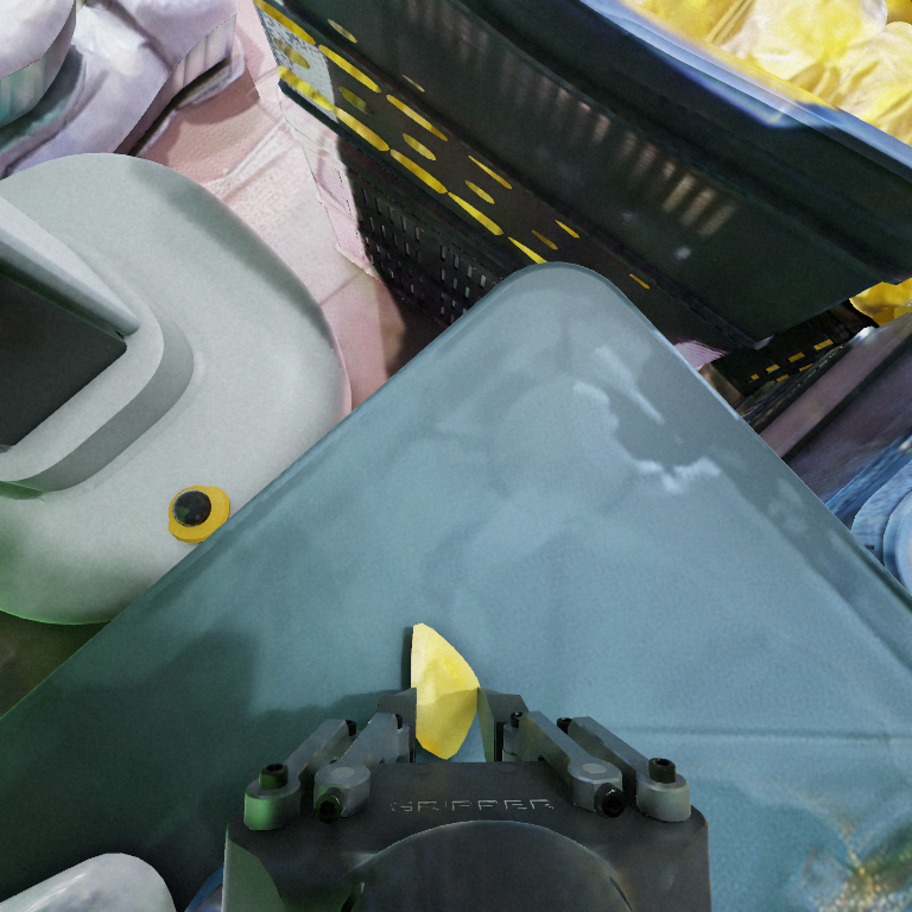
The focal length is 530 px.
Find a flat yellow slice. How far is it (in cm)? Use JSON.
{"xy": [438, 683], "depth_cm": 21.5}
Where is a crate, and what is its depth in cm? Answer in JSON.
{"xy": [426, 251], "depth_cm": 71.0}
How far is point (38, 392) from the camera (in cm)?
49.1
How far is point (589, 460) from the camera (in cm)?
24.3
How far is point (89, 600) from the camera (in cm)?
59.9
